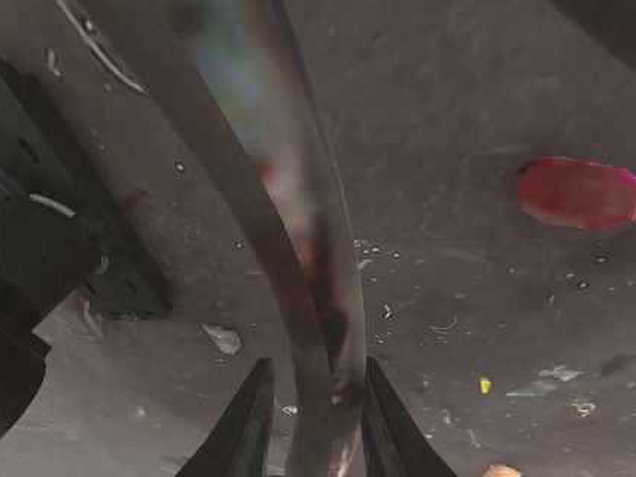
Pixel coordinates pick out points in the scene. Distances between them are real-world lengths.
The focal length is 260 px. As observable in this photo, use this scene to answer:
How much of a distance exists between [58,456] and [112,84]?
1055 millimetres

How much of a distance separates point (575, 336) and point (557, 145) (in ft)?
0.591

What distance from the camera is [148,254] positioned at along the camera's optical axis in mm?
211

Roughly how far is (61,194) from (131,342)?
0.690 ft

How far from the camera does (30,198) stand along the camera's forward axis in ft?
0.485

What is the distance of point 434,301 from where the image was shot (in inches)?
9.22

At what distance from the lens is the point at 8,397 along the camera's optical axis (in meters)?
0.102

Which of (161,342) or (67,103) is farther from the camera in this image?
(161,342)

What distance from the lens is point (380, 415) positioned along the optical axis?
0.066 m

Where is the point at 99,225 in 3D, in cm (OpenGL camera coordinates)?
(-14.6, 0.8, -16.5)

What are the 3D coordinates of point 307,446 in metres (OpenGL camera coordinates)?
(-0.004, -0.073, -0.092)

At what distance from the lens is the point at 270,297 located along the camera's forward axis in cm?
24.7

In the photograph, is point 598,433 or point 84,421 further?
point 84,421

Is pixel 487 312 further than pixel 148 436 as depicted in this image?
No

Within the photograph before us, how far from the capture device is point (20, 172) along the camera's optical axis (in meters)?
0.148

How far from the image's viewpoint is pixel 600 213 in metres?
0.116

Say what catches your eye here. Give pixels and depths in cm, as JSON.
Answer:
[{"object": "curved brown handlebar", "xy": [237, 91], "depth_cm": 2.5}, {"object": "grey scrap", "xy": [219, 334], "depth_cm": 27.7}]

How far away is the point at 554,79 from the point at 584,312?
0.614 ft
